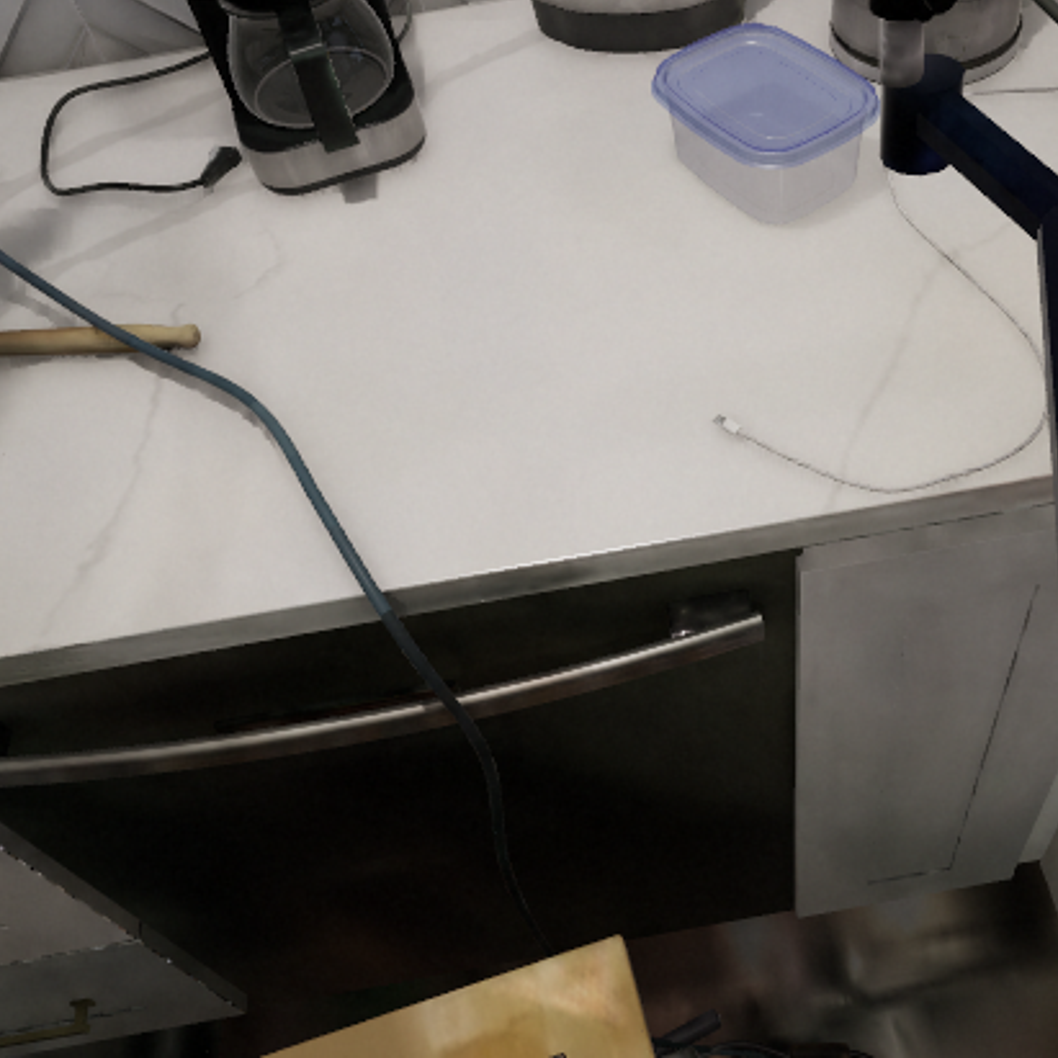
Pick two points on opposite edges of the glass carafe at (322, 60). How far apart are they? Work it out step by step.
Actual size ~ 12.3 cm
Endpoints: (234, 84), (391, 42)
Size in the image = sqrt((391 - 234)**2 + (84 - 42)**2) = 163 px
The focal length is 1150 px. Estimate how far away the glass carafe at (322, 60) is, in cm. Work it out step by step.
Depth = focal length * actual size / size in the image = 1150 * 12.3 / 163 = 86.8 cm
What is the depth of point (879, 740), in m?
0.94
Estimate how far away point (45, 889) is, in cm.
94.7
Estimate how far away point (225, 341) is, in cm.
81.2
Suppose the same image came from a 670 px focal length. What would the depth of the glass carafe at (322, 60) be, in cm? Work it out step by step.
Depth = focal length * actual size / size in the image = 670 * 12.3 / 163 = 50.6 cm
